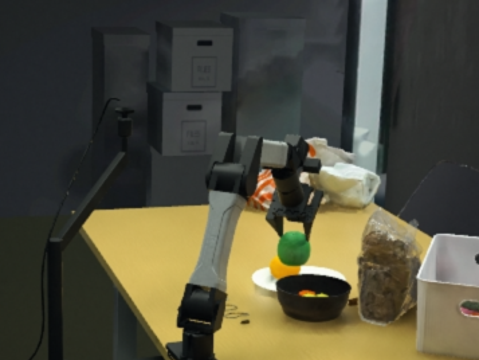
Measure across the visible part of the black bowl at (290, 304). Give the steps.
Physical size: about 15.7 cm
Opposite edges: (277, 298), (348, 298)
Size in pixels = 348 - 277 = 71 px
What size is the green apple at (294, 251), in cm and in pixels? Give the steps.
Physical size: about 8.4 cm
Opposite edges: (294, 231), (294, 265)
Size in pixels = 265 - 231 = 34 px
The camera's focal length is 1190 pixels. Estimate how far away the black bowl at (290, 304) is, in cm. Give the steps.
Depth = focal length * physical size / size in pixels = 1190 * 15.7 / 71 = 263.1 cm
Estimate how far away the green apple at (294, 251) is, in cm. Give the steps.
Depth = focal length * physical size / size in pixels = 1190 * 8.4 / 34 = 294.0 cm
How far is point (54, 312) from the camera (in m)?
2.560
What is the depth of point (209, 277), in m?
2.348
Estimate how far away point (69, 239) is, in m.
2.565
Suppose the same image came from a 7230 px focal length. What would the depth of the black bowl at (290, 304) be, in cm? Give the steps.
Depth = focal length * physical size / size in pixels = 7230 * 15.7 / 71 = 1598.7 cm
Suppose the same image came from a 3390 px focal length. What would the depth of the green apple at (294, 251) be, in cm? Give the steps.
Depth = focal length * physical size / size in pixels = 3390 * 8.4 / 34 = 837.5 cm
